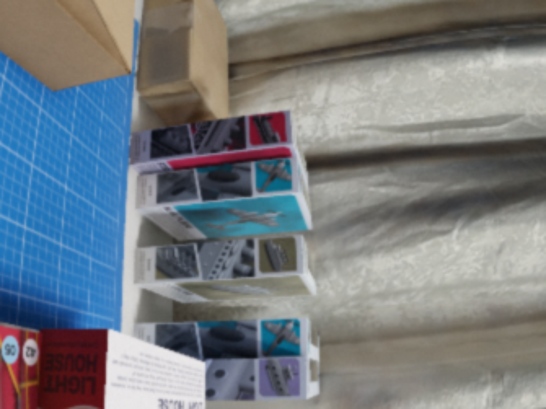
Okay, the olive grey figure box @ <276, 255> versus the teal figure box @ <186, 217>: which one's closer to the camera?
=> olive grey figure box
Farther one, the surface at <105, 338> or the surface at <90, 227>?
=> surface at <90, 227>
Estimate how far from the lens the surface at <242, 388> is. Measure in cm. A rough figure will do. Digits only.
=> 46
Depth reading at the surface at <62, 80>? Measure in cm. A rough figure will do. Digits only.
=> 37
